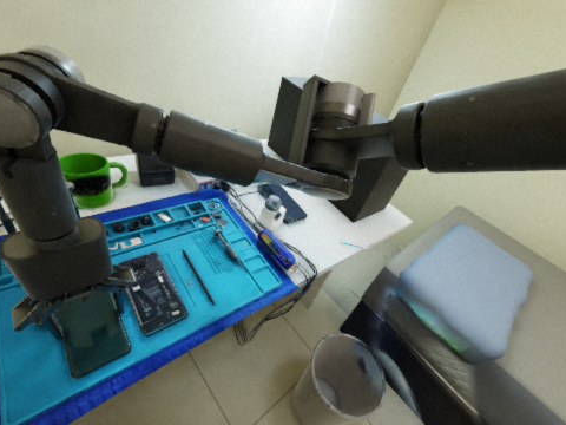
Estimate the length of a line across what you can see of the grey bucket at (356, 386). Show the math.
True size ≈ 29.1 cm
Edges: (300, 378), (384, 378)
Size in the image = 384 - 300 = 84 px
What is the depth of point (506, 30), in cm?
128.9
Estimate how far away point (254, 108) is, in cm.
102.6
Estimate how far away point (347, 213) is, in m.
0.816
